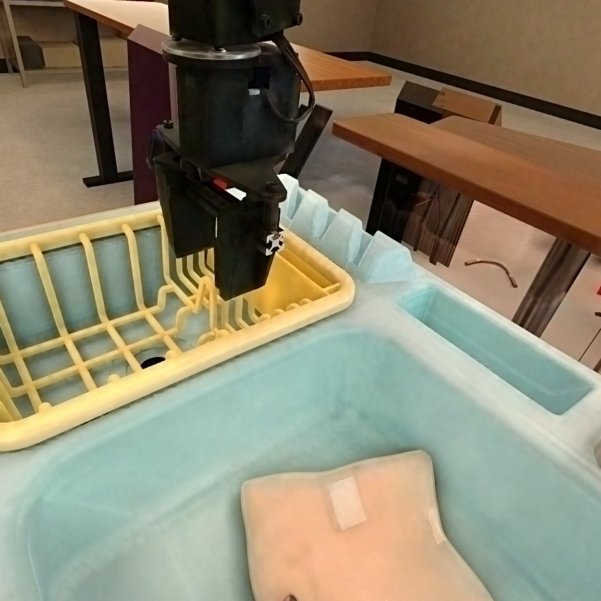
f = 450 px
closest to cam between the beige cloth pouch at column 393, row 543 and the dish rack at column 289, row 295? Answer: the beige cloth pouch
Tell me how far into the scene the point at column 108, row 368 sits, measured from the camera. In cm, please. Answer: approx. 25.6 cm
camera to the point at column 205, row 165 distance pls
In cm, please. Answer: approx. 20.1 cm
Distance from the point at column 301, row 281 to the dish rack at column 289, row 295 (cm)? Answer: approx. 1.5 cm
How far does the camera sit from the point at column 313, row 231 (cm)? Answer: approx. 28.2 cm
